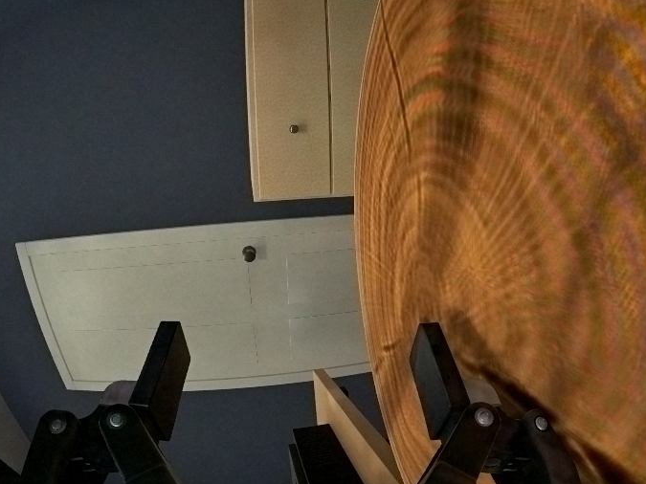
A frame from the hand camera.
When pixel column 212, row 356 and pixel column 458, row 240 are compared by camera distance, the farther is pixel column 212, row 356.
Between pixel column 261, row 227 and pixel column 341, row 337, the one lying at greater depth is pixel column 341, row 337.
Pixel column 74, row 315 is at a depth of 1.37 metres.
The picture puts pixel column 77, row 6 at a depth of 0.94 metres.
